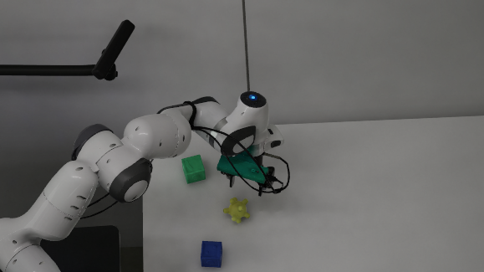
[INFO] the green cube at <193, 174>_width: 0.06 meters
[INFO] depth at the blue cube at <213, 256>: 4.50 meters
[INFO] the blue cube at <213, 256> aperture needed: 0.06 meters
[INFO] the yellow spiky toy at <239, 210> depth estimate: 4.55 meters
